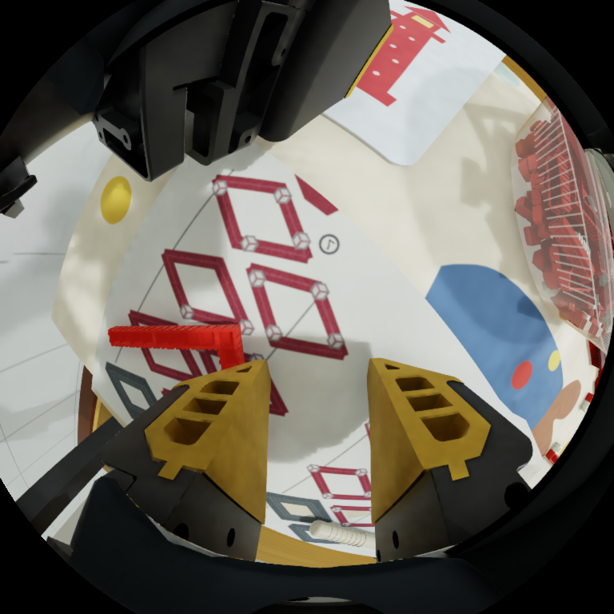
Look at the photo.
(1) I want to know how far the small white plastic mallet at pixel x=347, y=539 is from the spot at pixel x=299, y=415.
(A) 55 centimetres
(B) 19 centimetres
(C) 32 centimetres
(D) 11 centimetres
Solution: (D) 11 centimetres
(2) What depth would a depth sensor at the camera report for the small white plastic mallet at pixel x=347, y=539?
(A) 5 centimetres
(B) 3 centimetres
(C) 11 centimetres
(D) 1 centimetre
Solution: (C) 11 centimetres
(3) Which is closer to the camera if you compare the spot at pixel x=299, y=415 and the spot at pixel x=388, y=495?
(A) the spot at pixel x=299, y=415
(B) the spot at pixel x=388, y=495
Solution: (B) the spot at pixel x=388, y=495
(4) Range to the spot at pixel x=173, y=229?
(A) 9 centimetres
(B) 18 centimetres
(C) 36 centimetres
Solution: (A) 9 centimetres
